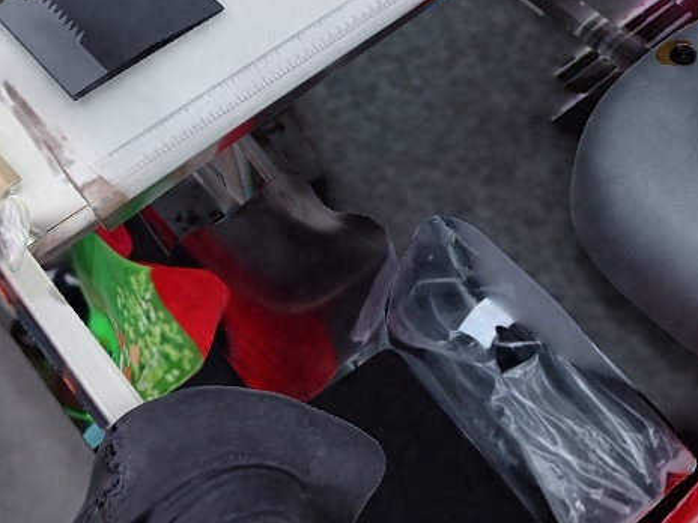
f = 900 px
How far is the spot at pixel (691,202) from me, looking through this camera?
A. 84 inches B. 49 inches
B. 49 inches
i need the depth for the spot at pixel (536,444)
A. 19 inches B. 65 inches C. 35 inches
C. 35 inches
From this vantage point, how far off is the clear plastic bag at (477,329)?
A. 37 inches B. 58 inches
A. 37 inches
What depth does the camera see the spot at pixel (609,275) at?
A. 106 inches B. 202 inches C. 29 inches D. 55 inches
D. 55 inches
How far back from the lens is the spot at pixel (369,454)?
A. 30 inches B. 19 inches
A. 30 inches
